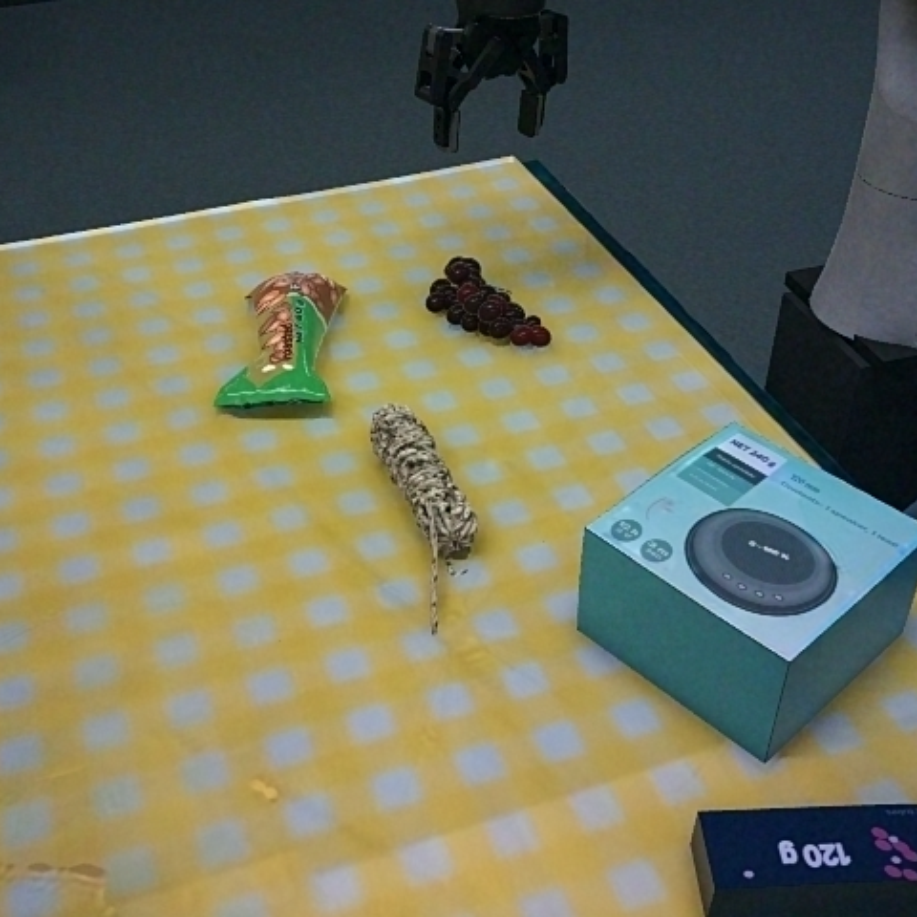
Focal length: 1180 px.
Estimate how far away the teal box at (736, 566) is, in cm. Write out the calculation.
Real size: about 19.3 cm
Opposite edges: (632, 492), (870, 662)
Size in pixels = sqrt((870 - 632)^2 + (662 - 492)^2) = 292 px
Distance = focal length * real size / size in pixels = 1180 * 19.3 / 292 = 78.0 cm
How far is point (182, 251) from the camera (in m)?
1.281
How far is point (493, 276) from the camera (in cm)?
122.5
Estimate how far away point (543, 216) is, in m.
1.324
